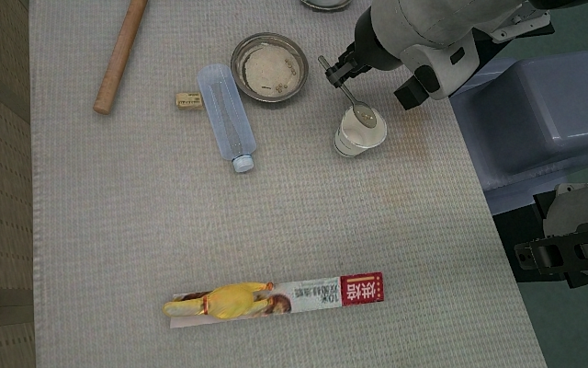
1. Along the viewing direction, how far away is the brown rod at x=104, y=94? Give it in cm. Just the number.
58.8
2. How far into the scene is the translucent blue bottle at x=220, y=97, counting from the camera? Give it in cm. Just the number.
58.0
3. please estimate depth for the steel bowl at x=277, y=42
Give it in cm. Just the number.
65.5
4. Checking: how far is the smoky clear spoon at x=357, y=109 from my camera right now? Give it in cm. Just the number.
56.3
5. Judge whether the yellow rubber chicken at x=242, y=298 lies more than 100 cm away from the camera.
No
